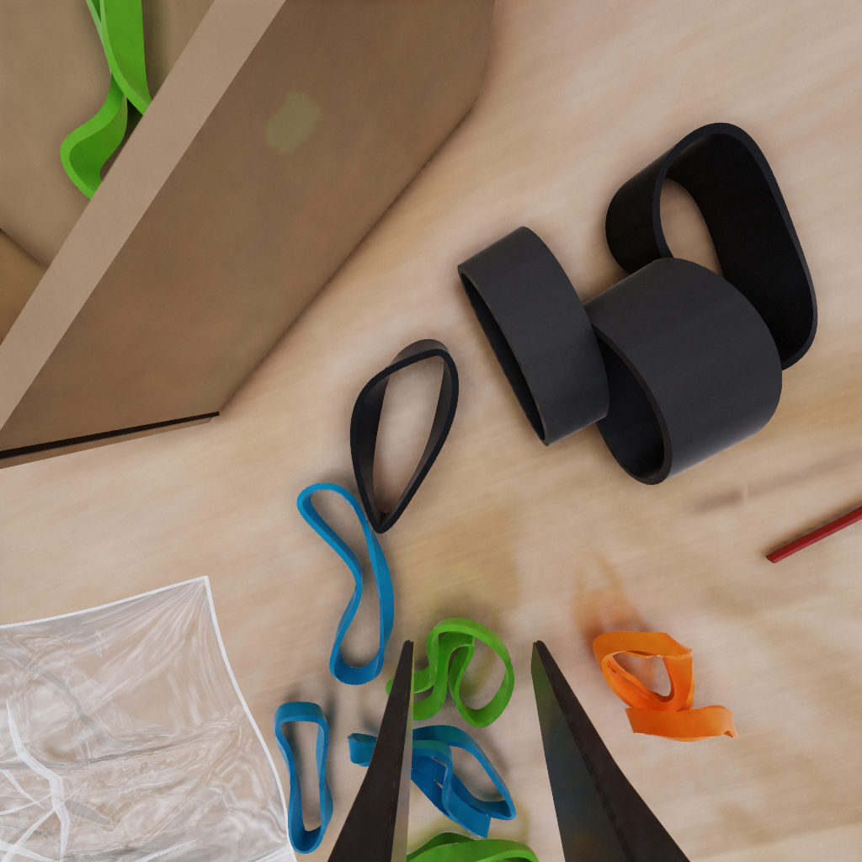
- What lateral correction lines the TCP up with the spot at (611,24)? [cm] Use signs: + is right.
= 2.7
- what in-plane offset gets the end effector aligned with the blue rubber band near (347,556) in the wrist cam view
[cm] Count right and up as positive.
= (-3.9, 3.1)
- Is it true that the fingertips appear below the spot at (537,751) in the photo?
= no
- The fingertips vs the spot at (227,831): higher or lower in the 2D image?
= higher
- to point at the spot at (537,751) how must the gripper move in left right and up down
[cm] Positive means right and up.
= (3.0, -6.3)
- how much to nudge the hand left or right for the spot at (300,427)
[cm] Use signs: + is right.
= -5.2
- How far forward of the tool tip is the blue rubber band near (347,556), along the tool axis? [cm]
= 0.6
